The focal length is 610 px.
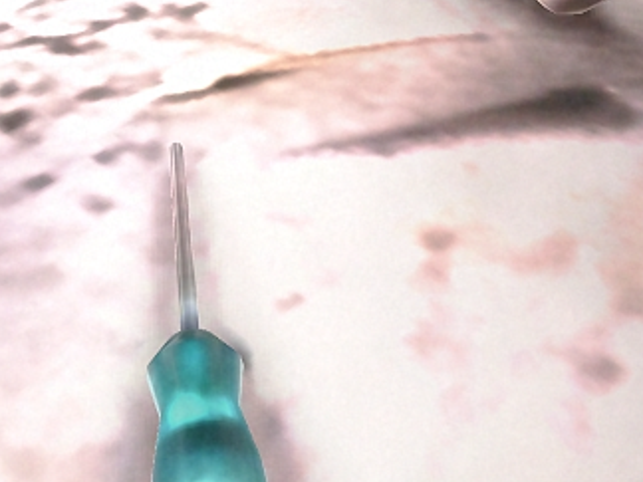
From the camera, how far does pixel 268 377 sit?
0.135 m

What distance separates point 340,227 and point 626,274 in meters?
0.075

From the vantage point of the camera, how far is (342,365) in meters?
0.140

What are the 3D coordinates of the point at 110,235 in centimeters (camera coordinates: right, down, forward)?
(-5.8, -0.2, 16.0)

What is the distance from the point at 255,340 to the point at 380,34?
15.3 centimetres

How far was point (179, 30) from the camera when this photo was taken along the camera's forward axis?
23.9cm

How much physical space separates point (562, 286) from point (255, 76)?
124 millimetres

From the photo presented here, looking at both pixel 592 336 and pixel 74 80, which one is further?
pixel 74 80

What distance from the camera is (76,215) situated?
0.539 ft

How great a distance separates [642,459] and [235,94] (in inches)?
6.21

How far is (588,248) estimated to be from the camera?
0.177m

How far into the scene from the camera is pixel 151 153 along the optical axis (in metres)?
0.186

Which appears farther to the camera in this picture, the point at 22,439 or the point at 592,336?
the point at 592,336

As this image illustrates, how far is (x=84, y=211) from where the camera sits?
16.6cm

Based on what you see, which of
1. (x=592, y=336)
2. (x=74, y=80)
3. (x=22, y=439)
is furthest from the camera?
(x=74, y=80)

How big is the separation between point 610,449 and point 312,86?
14.6 cm

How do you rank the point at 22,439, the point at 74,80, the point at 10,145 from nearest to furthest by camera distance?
the point at 22,439
the point at 10,145
the point at 74,80

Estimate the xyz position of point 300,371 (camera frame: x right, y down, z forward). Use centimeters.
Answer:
(-0.5, 3.0, 13.8)

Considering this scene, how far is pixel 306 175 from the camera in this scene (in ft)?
0.613

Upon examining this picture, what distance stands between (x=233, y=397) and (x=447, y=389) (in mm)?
52

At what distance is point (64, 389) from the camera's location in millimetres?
126

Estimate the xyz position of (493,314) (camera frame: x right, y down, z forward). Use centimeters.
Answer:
(4.1, 1.9, 15.7)

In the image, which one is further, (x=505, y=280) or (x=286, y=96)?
(x=286, y=96)
